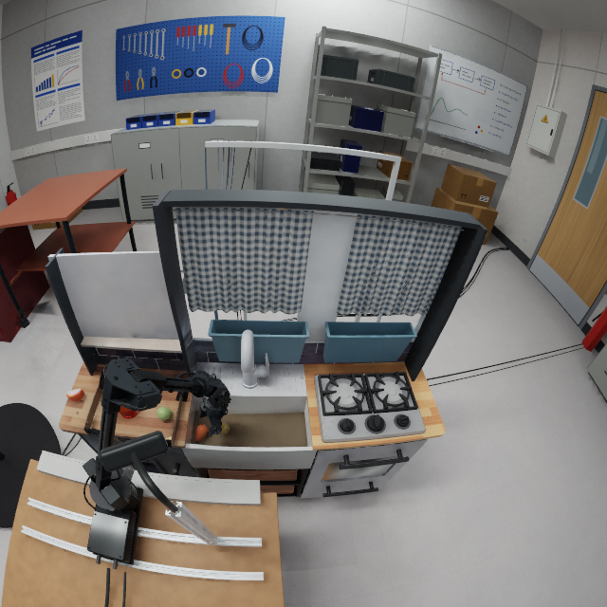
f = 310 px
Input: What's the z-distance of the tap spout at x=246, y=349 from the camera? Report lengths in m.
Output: approximately 0.673 m
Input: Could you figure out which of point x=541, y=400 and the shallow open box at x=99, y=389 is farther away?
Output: point x=541, y=400
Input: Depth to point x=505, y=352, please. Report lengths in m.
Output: approximately 1.804 m
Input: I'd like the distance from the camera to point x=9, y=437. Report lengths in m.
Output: approximately 0.927 m
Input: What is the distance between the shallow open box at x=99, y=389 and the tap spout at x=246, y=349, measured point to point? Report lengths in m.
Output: approximately 0.484 m
